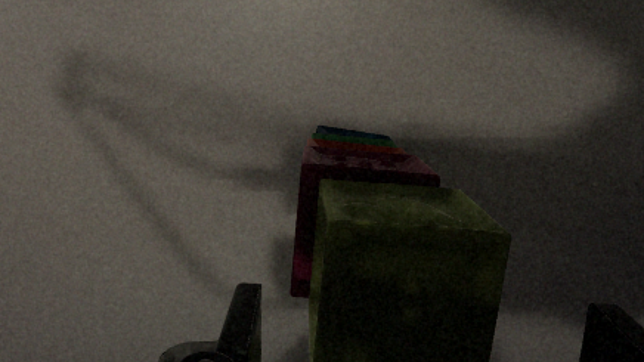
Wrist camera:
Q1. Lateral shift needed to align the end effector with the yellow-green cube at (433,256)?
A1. Right: 7 millimetres.

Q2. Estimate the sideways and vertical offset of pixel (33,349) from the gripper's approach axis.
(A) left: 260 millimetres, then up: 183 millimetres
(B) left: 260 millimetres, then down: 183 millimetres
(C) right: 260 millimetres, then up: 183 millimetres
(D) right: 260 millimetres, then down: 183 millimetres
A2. (B)

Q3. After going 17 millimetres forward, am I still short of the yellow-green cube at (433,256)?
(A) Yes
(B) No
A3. (B)

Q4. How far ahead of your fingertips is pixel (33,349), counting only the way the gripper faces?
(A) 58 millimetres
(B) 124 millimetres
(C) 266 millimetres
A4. (C)

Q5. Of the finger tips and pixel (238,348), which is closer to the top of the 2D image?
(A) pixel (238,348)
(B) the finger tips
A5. (B)

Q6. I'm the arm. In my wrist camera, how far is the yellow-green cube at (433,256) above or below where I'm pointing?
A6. Up: 11 millimetres.

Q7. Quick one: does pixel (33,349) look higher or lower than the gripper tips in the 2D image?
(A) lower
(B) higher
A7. (A)

